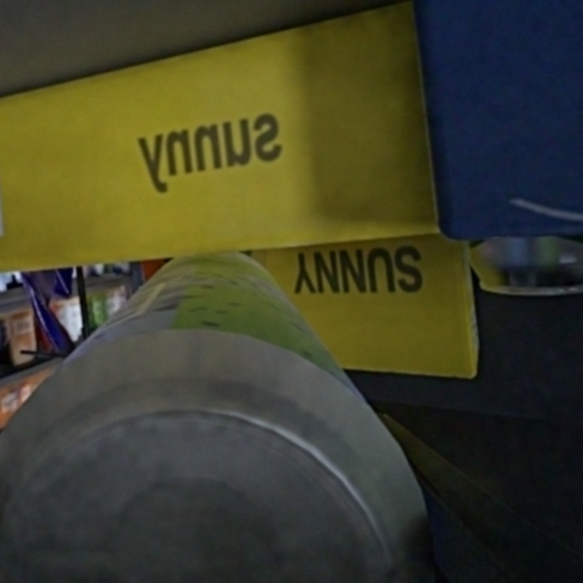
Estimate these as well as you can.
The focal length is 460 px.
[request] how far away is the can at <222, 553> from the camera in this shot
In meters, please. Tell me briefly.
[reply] From the lens, the can at <222, 553> is about 0.071 meters away.
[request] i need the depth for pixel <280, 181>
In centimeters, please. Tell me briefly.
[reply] In this image, the depth of pixel <280, 181> is roughly 14.3 centimeters.
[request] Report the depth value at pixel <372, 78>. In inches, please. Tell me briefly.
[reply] Pixel <372, 78> is at a depth of 5.4 inches.
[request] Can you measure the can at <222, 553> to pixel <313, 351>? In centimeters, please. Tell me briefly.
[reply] From the can at <222, 553> to pixel <313, 351> it is 3.2 centimeters.
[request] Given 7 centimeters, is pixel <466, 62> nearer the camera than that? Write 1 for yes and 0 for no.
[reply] 0
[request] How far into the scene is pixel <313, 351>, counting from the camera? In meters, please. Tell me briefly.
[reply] Along the camera's viewing axis, pixel <313, 351> is 0.076 meters out.
